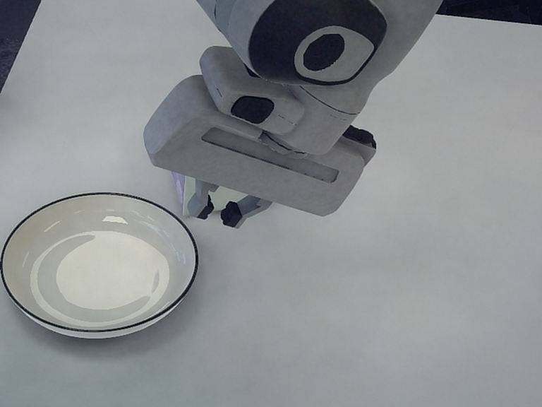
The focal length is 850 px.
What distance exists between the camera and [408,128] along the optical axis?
105.9 centimetres

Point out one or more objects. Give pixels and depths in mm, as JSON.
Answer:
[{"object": "white plate", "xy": [130, 271], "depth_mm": 816}]

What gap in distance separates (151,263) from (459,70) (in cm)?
56.9

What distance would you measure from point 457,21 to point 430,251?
515mm

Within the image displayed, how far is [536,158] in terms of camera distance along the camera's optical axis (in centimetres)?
104.2

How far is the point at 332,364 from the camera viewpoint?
772 mm

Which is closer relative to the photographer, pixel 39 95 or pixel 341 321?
pixel 341 321

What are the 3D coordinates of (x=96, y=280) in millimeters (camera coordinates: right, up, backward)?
(-166, -73, -804)

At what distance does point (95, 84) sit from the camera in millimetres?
1057

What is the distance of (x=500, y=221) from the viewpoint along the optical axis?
94.6 cm

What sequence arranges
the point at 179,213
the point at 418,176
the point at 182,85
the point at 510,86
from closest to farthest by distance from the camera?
the point at 182,85 < the point at 179,213 < the point at 418,176 < the point at 510,86

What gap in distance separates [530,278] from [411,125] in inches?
10.61

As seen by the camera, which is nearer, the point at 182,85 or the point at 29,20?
the point at 182,85

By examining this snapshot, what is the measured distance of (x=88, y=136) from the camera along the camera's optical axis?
3.214 feet

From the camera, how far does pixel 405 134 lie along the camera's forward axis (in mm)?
1050

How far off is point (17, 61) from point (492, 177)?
0.61m

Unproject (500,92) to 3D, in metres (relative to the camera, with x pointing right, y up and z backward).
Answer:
(0.310, 0.149, -1.145)

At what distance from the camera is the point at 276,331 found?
793 millimetres
